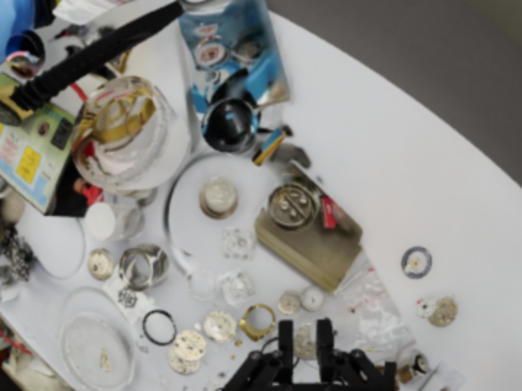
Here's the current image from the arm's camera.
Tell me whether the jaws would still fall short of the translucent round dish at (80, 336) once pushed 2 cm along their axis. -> Yes.
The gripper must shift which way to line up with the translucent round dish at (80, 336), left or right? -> Left.
